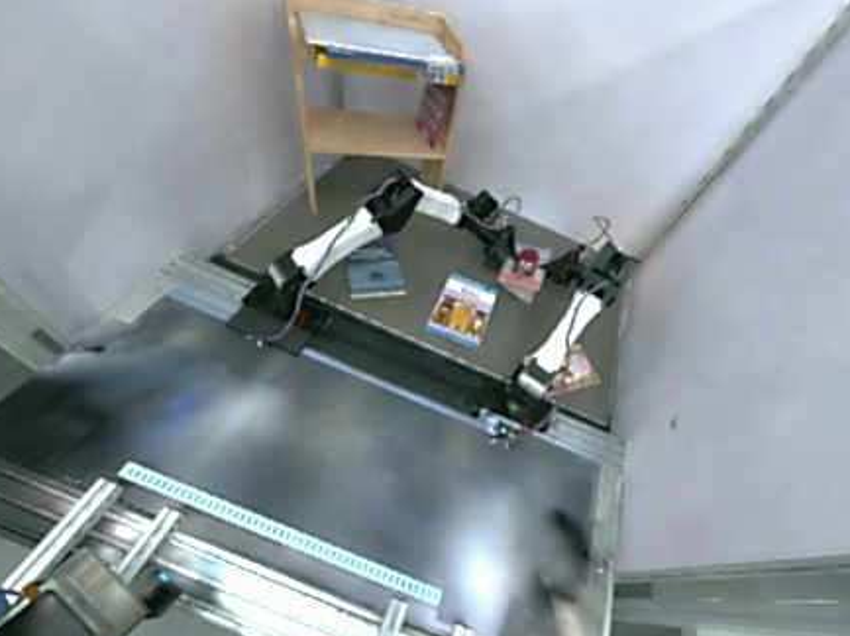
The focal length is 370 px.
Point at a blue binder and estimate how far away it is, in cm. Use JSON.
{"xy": [336, 53], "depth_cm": 76.2}
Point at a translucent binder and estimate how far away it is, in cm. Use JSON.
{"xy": [385, 42], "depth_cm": 86.4}
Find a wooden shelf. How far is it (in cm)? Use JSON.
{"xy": [371, 140], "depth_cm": 105.9}
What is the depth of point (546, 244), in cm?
135.5
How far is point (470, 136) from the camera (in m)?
1.265
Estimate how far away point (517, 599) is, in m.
0.717
